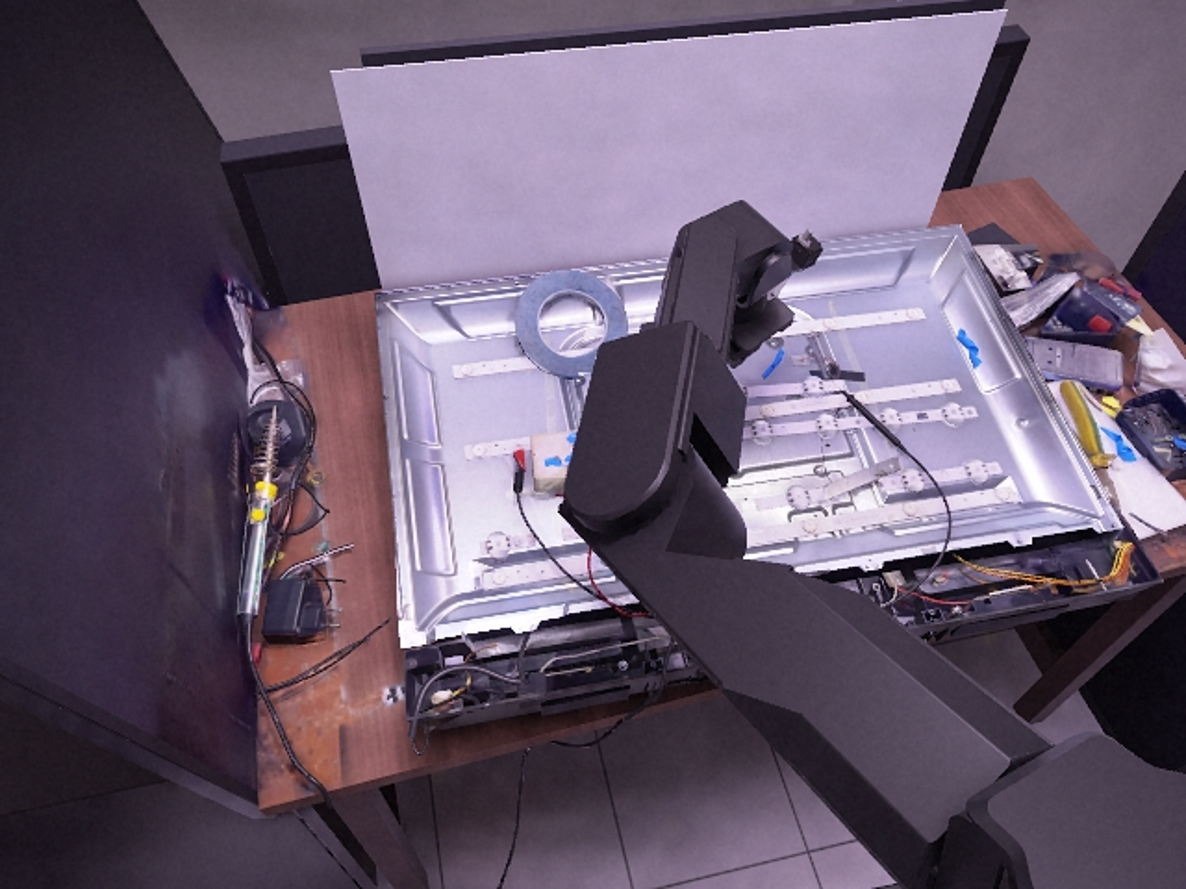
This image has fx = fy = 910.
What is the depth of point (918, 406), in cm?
103.1
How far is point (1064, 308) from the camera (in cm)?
115.2
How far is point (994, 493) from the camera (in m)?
0.97
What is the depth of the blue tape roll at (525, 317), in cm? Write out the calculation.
Physical span: about 13.3 cm
Edges: (530, 360), (605, 281)
Span in the image = sqrt((605 - 530)^2 + (360 - 281)^2) = 109 px
Depth = focal length * physical span / span in the image = 910 * 13.3 / 109 = 111.0 cm
